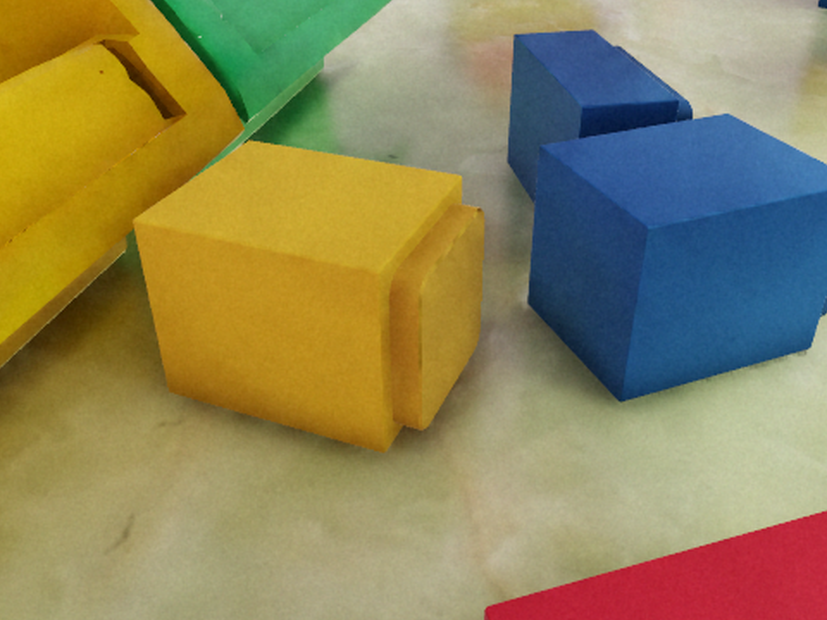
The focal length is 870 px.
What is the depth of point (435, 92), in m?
0.260
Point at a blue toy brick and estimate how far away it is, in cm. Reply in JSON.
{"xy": [695, 297], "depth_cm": 13.1}
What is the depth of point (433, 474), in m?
0.125
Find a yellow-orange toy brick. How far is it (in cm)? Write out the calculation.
Pixel: (286, 338)
Endpoints: (143, 267), (480, 323)
Apparent size = sqrt((480 - 143)**2 + (323 - 267)**2) = 342 px
Real size ~ 5.2 cm
Depth = focal length * real size / apparent size = 870 * 5.2 / 342 = 13.2 cm
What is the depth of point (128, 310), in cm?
16.2
